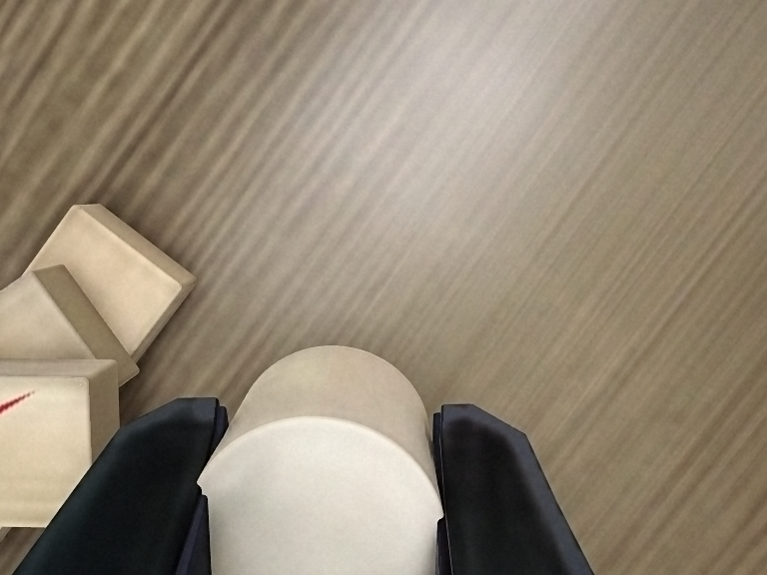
Prompt: Relative to my fingertips, how far to the side is the light wooden block at column 129, row 291? Round it.
Response: left 5 cm

Prompt: Advance the TCP 5 cm along its approach direction: would it remain short of the light wooden block at column 129, row 291?
Response: yes

